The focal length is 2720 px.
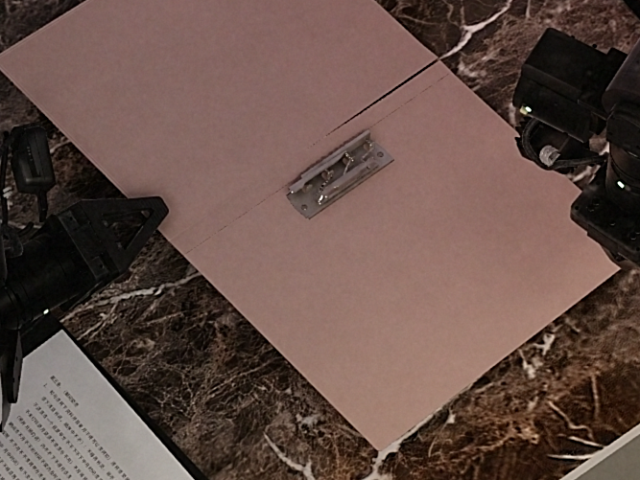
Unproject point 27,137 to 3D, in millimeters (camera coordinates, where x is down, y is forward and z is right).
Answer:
(-83, 2191, -235)

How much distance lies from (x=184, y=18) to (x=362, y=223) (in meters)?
0.251

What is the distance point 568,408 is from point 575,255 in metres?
0.132

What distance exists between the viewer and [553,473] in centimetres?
219.8

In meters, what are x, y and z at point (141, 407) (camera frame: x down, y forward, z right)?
(0.137, 2.227, -0.146)

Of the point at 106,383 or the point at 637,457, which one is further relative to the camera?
the point at 106,383

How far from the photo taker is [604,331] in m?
2.250

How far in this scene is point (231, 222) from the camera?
7.346 feet

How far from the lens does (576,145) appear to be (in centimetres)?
205.2

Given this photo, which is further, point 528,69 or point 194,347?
point 194,347

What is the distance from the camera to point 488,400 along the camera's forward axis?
2.226 meters

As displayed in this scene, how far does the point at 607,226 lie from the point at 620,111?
16.8 centimetres

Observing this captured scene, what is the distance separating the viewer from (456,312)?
87.28 inches

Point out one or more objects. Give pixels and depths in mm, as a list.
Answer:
- pink folder [447,277]: 2235 mm

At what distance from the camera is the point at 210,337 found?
2.253 metres

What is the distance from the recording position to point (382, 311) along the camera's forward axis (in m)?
2.209

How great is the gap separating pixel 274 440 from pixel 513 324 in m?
0.216
